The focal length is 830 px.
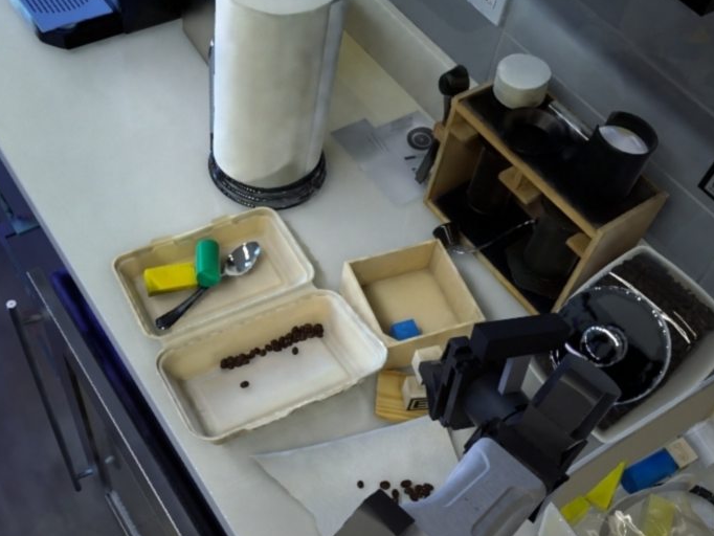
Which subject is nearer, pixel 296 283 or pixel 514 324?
pixel 514 324

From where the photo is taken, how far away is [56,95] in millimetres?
1211

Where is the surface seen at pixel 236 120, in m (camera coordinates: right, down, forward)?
(-0.150, -0.183, 1.024)

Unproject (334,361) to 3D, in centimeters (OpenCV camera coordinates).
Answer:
(-2.7, 11.1, 98.4)

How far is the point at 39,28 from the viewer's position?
1252 millimetres

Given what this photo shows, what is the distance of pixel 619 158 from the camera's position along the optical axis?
2.930ft

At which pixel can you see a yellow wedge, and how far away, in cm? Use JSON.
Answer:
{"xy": [607, 489], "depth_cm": 90.9}

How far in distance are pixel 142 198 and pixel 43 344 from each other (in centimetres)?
67.0

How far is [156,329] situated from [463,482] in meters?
0.523

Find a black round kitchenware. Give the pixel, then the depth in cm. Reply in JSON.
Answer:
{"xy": [543, 128], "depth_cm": 99.8}

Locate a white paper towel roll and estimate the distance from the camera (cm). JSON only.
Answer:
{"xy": [265, 114], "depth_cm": 99.9}

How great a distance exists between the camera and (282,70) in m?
0.947

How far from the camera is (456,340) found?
803mm

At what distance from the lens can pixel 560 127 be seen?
3.239 ft

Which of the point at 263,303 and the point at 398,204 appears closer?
the point at 263,303

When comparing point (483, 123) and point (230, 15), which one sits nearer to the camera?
point (230, 15)

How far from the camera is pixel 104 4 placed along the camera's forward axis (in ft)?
4.216

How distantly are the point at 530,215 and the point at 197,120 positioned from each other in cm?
50.4

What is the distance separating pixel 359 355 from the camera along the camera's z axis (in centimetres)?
97.5

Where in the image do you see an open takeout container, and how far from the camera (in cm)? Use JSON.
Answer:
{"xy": [233, 408], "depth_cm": 92.9}

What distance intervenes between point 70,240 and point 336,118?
0.437 m
